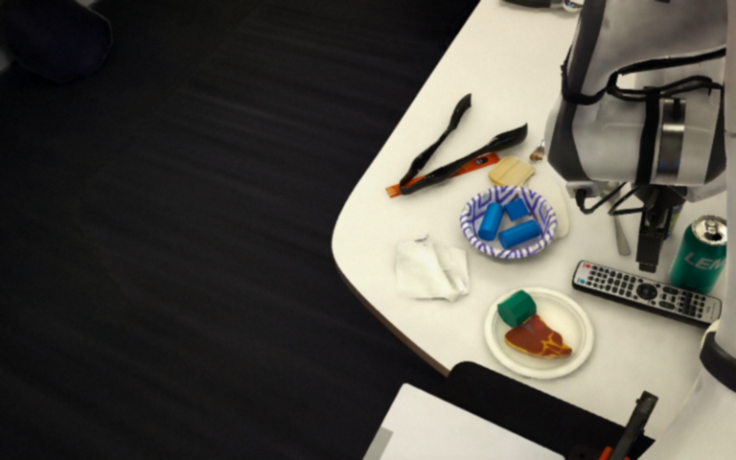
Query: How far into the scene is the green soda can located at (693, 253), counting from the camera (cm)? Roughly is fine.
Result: 93
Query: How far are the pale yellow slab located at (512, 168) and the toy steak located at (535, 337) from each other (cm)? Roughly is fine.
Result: 35
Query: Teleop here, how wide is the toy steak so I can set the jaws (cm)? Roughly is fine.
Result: 7
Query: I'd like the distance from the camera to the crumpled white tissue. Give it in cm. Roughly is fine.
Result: 105
